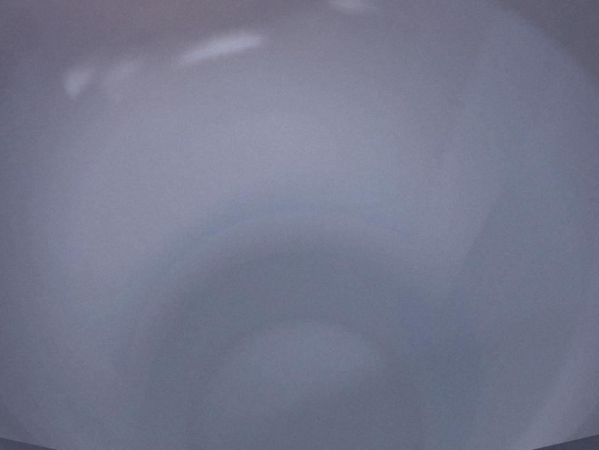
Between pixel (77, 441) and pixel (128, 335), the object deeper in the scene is pixel (128, 335).
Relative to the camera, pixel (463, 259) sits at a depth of 12 cm.
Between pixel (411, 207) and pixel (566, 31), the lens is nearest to pixel (566, 31).
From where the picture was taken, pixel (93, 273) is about 11 cm away.
